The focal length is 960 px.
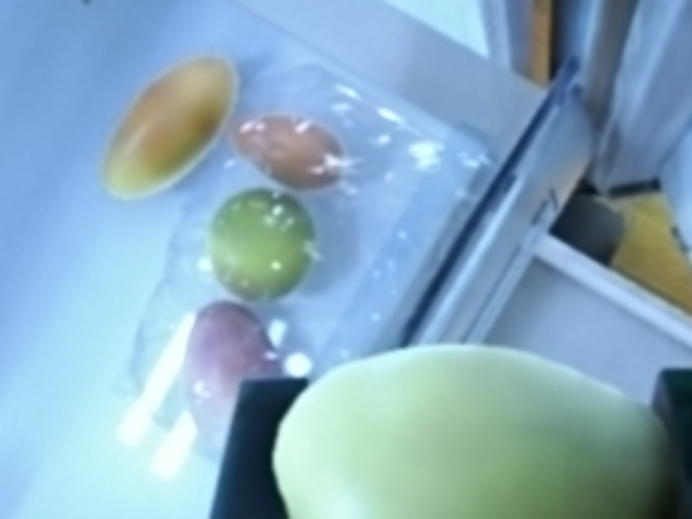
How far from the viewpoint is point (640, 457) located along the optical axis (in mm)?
87

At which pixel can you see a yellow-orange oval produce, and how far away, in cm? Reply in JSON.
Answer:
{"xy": [177, 124], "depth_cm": 49.3}

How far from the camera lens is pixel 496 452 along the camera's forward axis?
0.267ft

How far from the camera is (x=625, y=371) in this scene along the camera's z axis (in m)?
0.695

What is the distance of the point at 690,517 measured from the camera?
8.4 centimetres

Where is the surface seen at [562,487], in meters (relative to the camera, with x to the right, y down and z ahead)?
(0.019, 0.020, 0.082)

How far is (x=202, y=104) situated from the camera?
49.7cm

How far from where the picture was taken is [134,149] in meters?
0.493

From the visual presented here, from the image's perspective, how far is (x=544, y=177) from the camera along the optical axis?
0.357m

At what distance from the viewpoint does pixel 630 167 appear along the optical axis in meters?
0.437

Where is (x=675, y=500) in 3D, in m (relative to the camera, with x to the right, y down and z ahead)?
(0.032, 0.023, 0.089)
